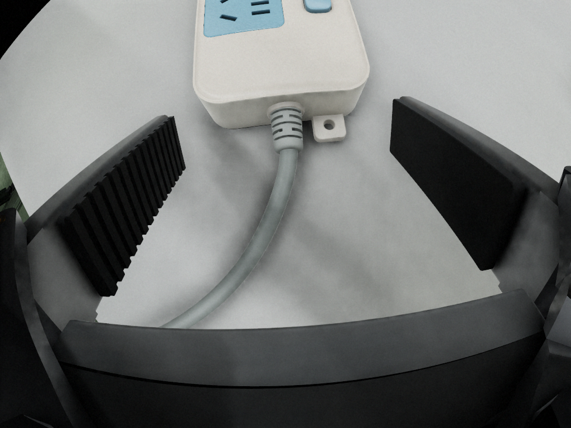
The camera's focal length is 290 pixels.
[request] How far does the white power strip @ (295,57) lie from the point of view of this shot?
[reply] About 0.099 m.
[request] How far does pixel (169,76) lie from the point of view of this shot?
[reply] About 0.131 m.
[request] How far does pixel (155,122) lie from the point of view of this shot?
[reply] About 0.084 m.
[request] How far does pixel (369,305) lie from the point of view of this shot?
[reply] About 0.118 m.
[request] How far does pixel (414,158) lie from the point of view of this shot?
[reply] About 0.079 m.
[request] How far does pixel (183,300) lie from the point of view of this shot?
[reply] About 0.121 m.
